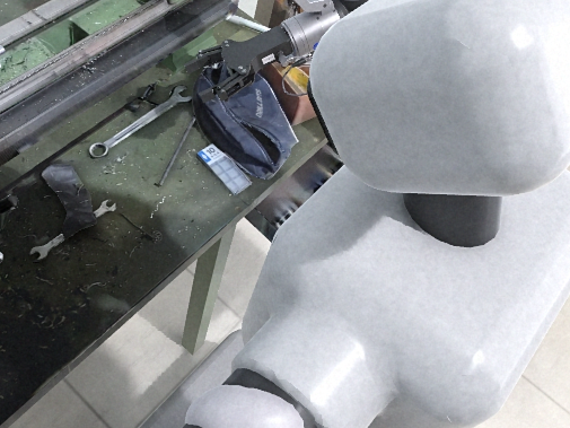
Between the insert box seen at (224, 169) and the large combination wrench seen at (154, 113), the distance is sixteen centimetres.
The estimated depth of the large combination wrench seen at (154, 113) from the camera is one hundred seven centimetres.
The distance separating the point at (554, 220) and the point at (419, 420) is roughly eighteen centimetres.
